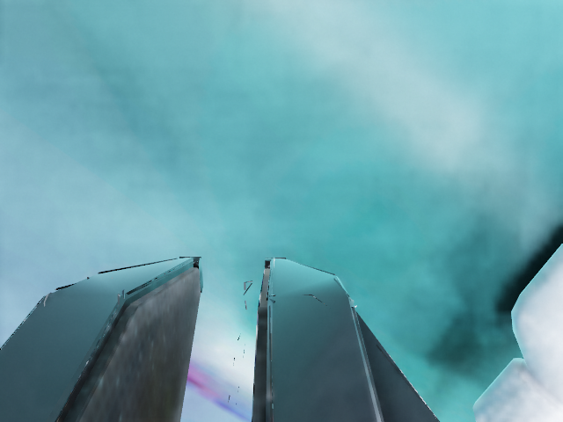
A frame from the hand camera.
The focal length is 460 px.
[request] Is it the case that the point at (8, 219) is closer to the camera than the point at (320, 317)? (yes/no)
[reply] no
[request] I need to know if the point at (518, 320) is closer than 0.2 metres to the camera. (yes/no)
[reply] yes
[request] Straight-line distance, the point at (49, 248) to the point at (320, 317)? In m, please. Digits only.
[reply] 0.075
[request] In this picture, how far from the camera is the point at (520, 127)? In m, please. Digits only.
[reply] 0.088
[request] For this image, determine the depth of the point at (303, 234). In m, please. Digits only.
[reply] 0.094
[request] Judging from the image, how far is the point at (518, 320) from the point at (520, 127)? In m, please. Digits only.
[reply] 0.037
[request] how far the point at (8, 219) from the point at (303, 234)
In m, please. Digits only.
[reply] 0.059
